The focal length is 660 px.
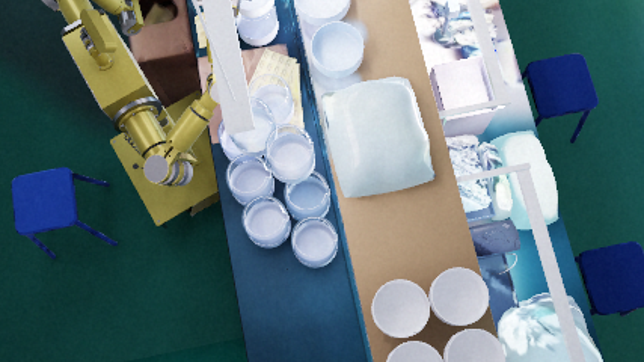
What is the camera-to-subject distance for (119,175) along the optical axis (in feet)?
11.39

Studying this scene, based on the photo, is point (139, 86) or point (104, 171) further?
point (104, 171)

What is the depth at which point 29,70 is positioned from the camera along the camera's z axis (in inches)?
143.23

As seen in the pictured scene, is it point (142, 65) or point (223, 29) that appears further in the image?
point (142, 65)

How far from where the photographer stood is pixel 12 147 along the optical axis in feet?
11.57

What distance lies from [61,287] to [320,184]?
5.144 feet

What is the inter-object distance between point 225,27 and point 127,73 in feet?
2.04

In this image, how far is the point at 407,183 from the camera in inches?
85.19

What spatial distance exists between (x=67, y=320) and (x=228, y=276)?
0.83 m

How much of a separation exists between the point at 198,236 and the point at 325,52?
143.7 centimetres

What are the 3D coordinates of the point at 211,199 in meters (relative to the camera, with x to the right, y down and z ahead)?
(-0.543, 0.093, 3.264)

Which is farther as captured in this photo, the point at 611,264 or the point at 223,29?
the point at 611,264

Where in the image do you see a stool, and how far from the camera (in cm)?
[608,287], 281.9 cm

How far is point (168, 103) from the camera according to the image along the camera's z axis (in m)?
3.39

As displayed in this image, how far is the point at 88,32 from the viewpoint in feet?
6.60

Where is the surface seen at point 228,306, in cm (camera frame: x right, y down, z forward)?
(-46.6, 62.7, 328.4)

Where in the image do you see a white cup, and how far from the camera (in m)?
(338, 58), 2.315 m

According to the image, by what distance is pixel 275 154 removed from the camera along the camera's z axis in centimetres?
249.0

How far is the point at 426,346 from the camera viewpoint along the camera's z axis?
6.663ft
